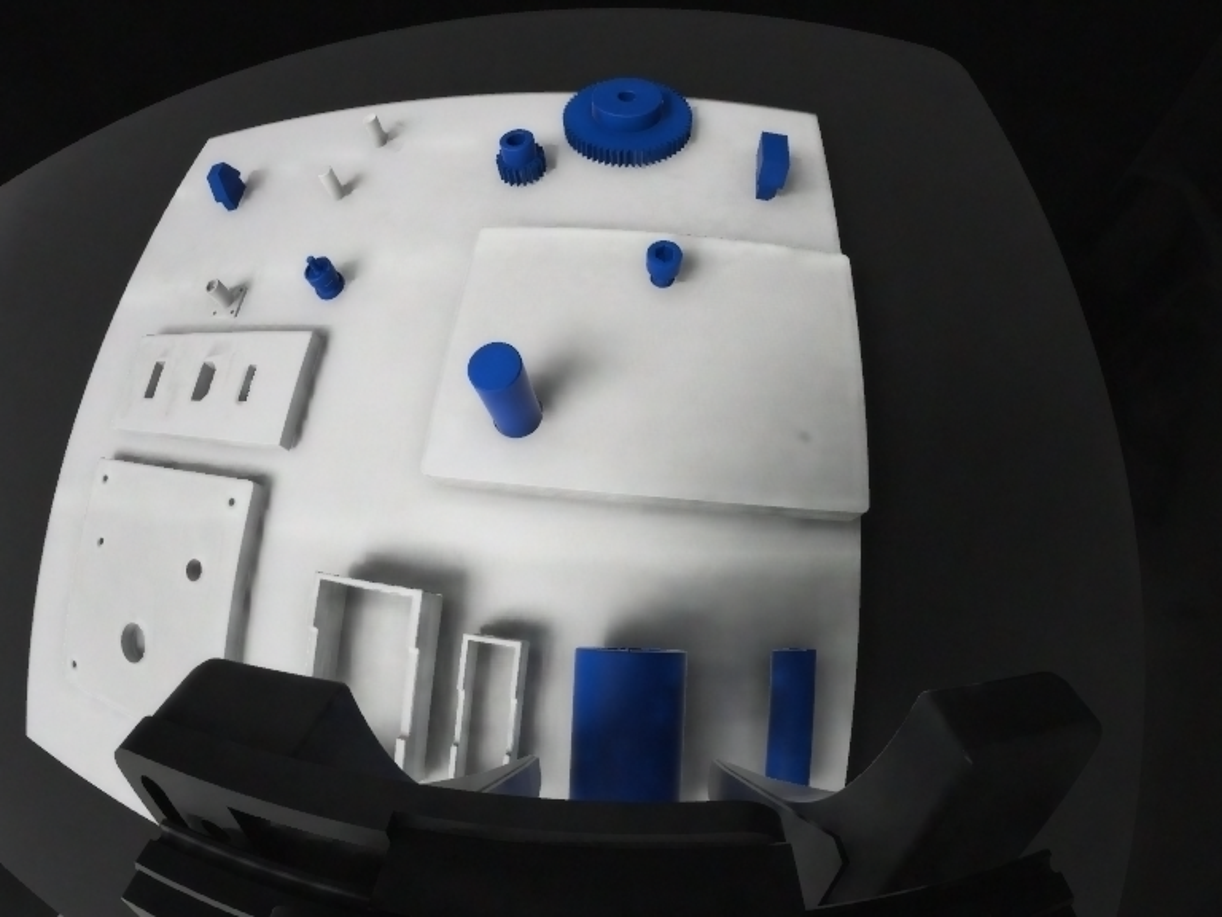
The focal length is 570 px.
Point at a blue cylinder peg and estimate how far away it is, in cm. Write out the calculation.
Location: (497, 389)
Endpoints: (482, 402), (528, 378)
Apparent size = sqrt((528 - 482)**2 + (402 - 378)**2) = 52 px
Physical size ~ 1.5 cm
Depth = focal length * physical size / apparent size = 570 * 1.5 / 52 = 16.4 cm
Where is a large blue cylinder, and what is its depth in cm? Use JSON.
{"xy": [622, 733], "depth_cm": 13.9}
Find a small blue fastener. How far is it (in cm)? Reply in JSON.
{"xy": [657, 258], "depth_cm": 18.9}
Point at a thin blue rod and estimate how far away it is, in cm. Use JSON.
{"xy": [790, 749], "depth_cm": 15.1}
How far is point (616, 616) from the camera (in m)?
0.180
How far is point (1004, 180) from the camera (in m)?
0.248
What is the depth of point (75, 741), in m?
0.162
